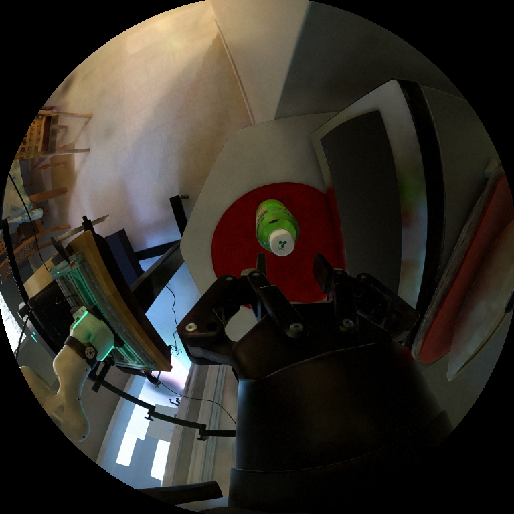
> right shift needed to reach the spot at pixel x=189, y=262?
no
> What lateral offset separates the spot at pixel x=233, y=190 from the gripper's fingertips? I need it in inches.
left 3.4
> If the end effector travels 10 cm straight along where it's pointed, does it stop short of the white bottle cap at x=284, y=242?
no
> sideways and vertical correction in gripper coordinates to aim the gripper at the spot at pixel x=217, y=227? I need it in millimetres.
left 127, down 35
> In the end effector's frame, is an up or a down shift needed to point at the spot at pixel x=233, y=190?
up
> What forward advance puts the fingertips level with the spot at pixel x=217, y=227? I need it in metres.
0.254
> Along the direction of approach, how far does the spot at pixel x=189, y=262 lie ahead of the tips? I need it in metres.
0.257
